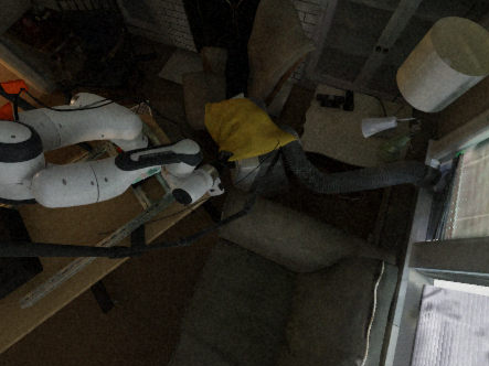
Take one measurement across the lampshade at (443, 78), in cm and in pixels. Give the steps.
Physical span ≈ 28.1 cm
Edge pixels: (418, 45), (458, 97)
Apparent span = √((458 - 418)² + (97 - 45)²) = 66 px
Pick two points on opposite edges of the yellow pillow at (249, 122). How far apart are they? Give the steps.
Physical span ≈ 28.9 cm
Edge pixels: (244, 98), (257, 155)
Apparent span = √((257 - 244)² + (155 - 98)²) = 58 px
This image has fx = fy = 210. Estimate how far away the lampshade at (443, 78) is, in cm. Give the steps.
Distance from the camera = focal length · physical span / apparent span = 210 · 28.1 / 66 = 89.4 cm
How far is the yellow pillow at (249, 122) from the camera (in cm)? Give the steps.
Distance from the camera = focal length · physical span / apparent span = 210 · 28.9 / 58 = 104.6 cm
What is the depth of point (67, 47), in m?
1.776
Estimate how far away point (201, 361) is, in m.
1.160
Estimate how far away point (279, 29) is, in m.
1.210
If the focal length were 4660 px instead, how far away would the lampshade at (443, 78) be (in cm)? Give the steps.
Distance from the camera = focal length · physical span / apparent span = 4660 · 28.1 / 66 = 1984.0 cm
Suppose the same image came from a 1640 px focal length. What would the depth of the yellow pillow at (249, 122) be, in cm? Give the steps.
Distance from the camera = focal length · physical span / apparent span = 1640 · 28.9 / 58 = 817.2 cm
